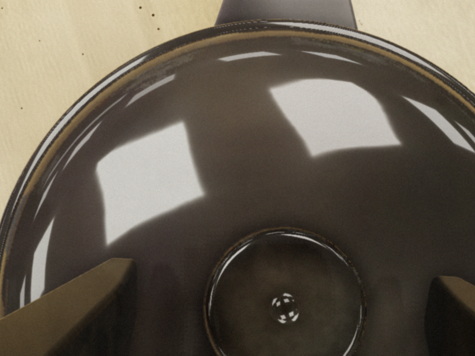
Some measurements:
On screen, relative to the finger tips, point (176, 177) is higher.
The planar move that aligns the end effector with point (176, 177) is 0.8 inches left and 0.5 inches up.
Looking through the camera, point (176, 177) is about 5.1 inches away.
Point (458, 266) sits 1.5 inches from the gripper's fingertips.
